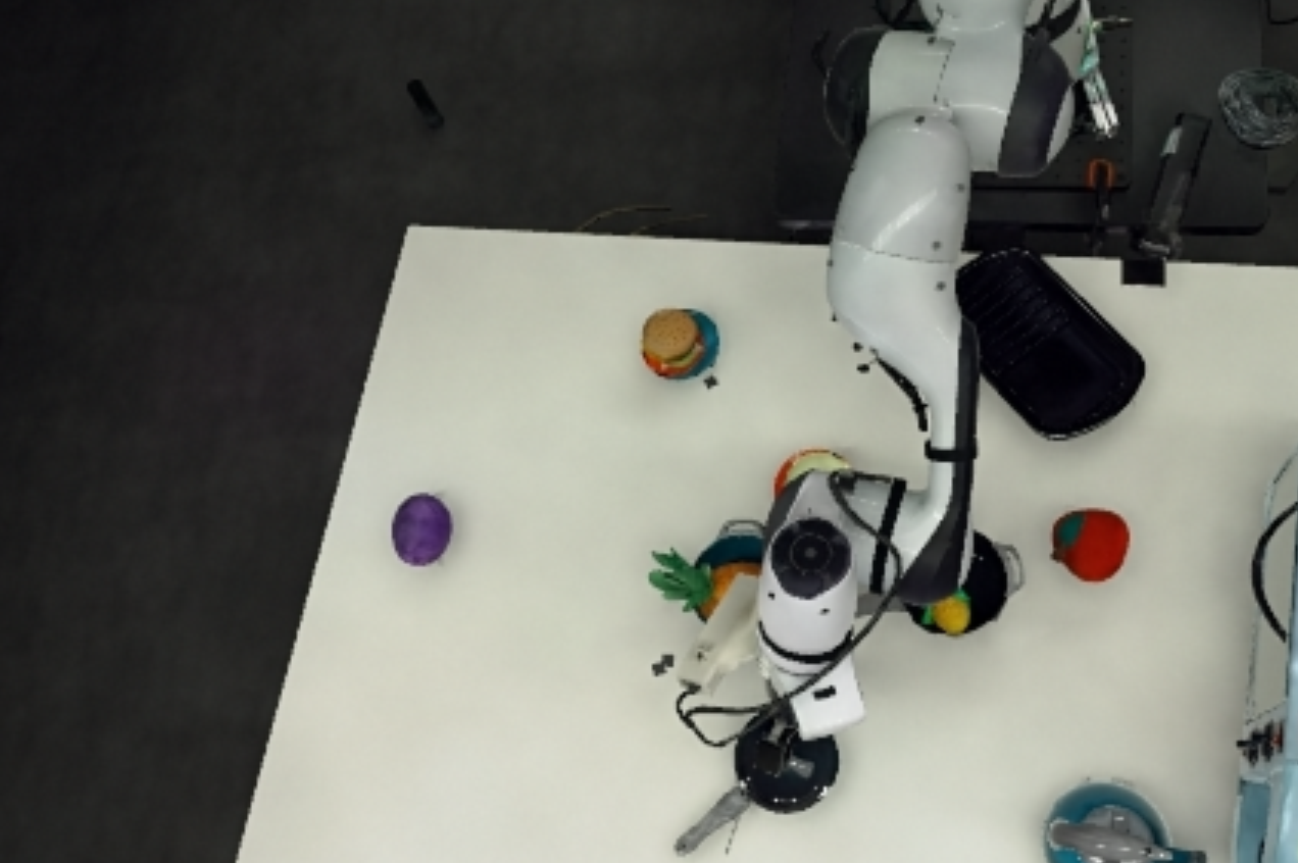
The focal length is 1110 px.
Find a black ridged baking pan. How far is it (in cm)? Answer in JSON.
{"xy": [1014, 319], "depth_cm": 134.9}
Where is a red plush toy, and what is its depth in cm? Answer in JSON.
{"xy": [1097, 549], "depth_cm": 117.3}
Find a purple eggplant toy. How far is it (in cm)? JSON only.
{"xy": [427, 518], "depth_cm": 133.9}
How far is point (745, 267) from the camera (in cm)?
143.9
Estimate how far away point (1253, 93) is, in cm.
137.1
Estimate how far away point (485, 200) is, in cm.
248.3
